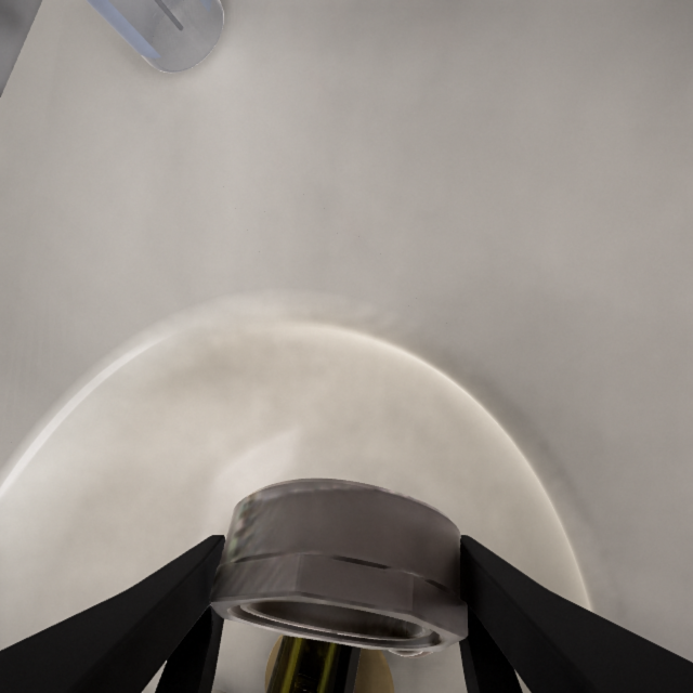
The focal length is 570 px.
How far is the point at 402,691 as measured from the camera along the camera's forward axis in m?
0.229

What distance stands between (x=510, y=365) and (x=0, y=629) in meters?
0.206

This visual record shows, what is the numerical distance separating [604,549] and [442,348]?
59mm

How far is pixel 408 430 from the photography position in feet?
0.738

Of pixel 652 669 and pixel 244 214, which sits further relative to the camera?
pixel 244 214

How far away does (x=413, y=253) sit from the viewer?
0.510ft

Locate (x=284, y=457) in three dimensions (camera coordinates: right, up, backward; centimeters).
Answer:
(-2.7, -4.8, -25.0)

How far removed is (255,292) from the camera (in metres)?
0.170

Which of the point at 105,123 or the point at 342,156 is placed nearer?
the point at 342,156

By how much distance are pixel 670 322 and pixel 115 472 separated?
0.196m

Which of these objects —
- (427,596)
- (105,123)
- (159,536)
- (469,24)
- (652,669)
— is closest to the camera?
(652,669)

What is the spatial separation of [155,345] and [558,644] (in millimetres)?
148

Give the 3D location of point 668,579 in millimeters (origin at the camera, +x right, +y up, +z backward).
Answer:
(68, -49, -122)

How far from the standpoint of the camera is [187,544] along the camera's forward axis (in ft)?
0.836

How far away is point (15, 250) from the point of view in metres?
0.206

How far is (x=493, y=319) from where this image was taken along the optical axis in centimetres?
14.5

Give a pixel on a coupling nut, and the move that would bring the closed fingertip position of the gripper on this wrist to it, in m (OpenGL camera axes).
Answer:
[367,540], offset (0.005, 0.013, 0.025)

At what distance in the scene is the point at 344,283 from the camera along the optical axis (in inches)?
6.31
